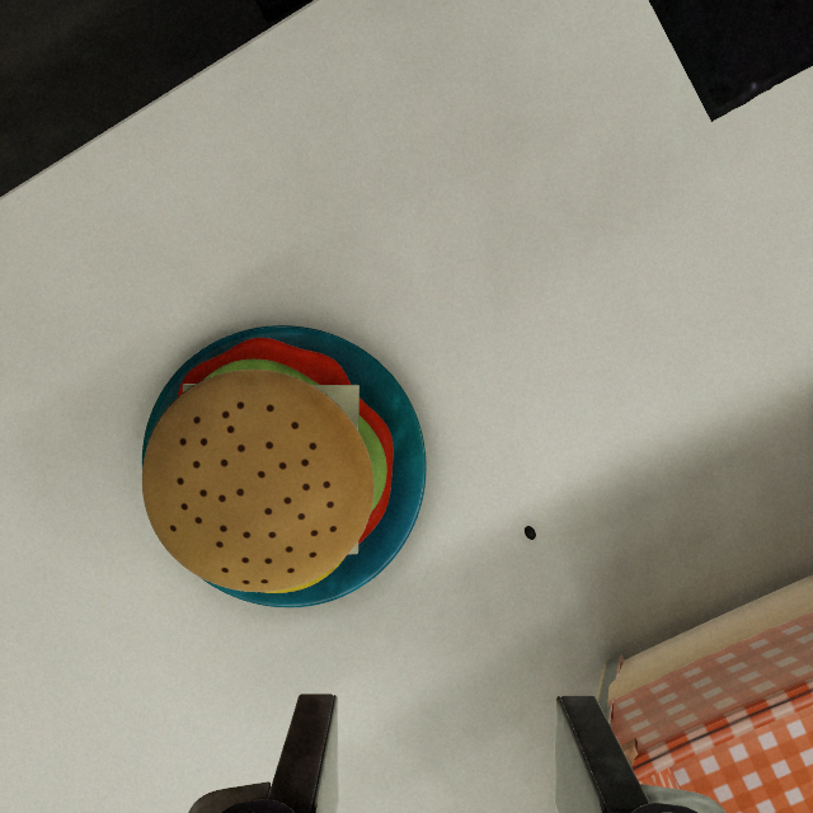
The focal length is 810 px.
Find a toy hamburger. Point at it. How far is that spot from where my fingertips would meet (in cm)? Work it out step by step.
Where the fingertips would meet: at (445, 742), depth ~ 15.0 cm
Toy hamburger: at (263, 489), depth ~ 22.4 cm
Forward = object depth - fingertip depth = 22.4 - 15.0 = 7.4 cm
Right of the fingertips ~ -4.7 cm
Down from the fingertips ~ -4.0 cm
Distance = sqrt(forward**2 + right**2 + down**2) = sqrt(7.4**2 + (-4.7)**2 + (-4.0)**2) = 9.6 cm
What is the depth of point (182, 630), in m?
0.297
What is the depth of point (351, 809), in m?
0.302
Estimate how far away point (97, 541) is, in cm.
29.5
